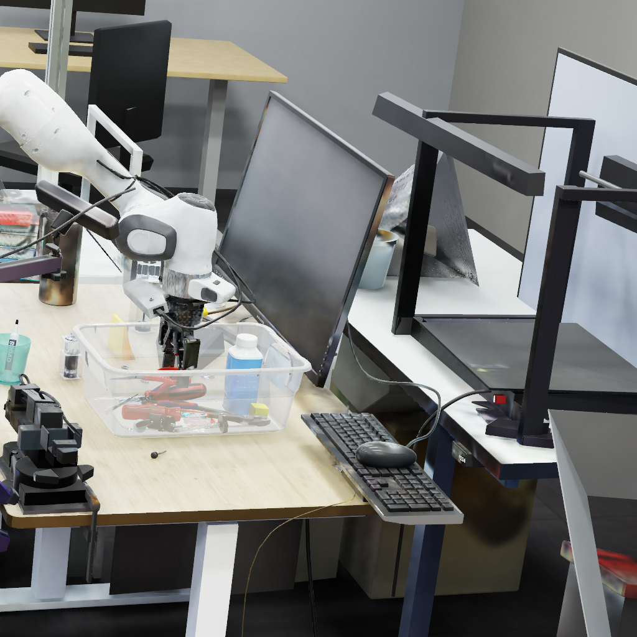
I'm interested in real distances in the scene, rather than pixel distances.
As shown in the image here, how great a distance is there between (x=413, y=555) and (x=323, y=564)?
1014mm

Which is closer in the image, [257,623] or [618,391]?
[618,391]

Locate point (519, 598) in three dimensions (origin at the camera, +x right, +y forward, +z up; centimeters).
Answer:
(51.7, 463.8, -71.8)

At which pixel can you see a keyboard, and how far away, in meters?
[394, 488], 3.021 meters

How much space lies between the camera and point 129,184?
3301mm

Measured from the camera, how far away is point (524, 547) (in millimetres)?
4631

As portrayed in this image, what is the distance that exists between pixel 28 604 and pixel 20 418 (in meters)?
1.28

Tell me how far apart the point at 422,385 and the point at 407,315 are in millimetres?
441

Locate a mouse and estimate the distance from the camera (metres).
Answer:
[384, 459], 3.070 metres

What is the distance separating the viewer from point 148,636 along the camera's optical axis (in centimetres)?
420.0

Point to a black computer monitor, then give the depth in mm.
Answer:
[297,286], 3596 mm

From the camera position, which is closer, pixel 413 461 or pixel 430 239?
pixel 413 461

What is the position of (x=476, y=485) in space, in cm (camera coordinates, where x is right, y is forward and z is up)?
(39.6, 451.6, -41.8)

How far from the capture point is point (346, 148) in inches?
138.12

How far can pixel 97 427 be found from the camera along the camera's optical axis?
3.27 meters

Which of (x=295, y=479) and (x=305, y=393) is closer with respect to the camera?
(x=295, y=479)

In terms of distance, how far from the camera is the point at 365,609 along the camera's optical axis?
14.662ft

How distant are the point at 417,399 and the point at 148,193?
66.0 cm

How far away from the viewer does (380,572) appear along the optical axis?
450.1 centimetres

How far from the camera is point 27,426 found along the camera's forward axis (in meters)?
2.92
